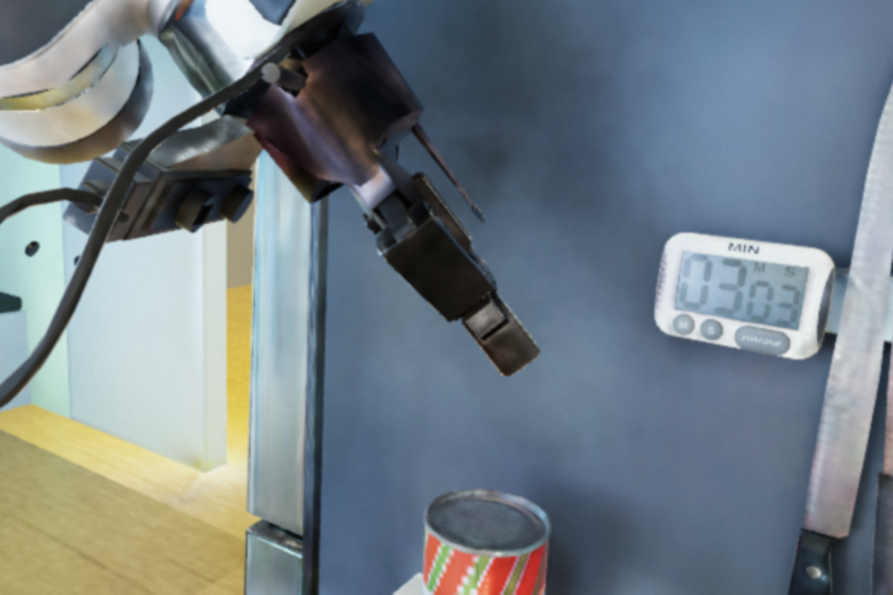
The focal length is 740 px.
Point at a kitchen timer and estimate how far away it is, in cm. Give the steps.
Position in the image: (749, 306)
Endpoints: (734, 347), (752, 240)
Span in the image = √((752 - 734)² + (347 - 240)²) = 109 px
Real span ≈ 5.8 cm
Depth = focal length × real span / span in the image = 740 × 5.8 / 109 = 39.4 cm
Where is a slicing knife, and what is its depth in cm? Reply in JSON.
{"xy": [835, 500], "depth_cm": 40.0}
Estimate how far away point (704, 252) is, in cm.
40.5
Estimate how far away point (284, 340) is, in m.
0.663
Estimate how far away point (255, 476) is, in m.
0.703
